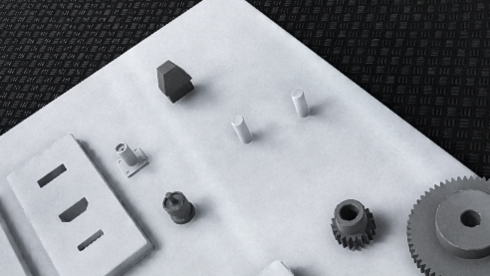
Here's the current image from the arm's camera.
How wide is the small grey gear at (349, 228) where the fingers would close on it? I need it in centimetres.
2.2 centimeters.
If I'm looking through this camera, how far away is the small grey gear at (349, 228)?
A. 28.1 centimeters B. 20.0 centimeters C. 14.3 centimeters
A.
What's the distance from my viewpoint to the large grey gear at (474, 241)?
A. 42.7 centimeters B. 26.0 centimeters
B.
